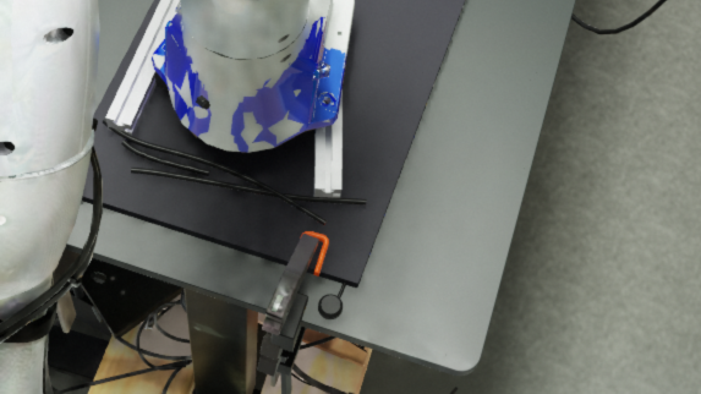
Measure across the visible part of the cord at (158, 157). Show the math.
Real size ≈ 9.0 cm
Edge pixels: (121, 144), (208, 176)
Size in the image = √((208 - 121)² + (176 - 144)²) = 93 px
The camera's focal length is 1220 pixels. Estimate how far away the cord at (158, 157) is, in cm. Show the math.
Distance = focal length × real size / size in the image = 1220 × 9.0 / 93 = 118.1 cm
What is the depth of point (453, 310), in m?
1.17
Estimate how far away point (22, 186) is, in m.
0.52
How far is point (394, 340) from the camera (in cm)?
114.8
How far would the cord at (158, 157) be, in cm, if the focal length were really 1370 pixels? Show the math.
Distance = focal length × real size / size in the image = 1370 × 9.0 / 93 = 132.6 cm
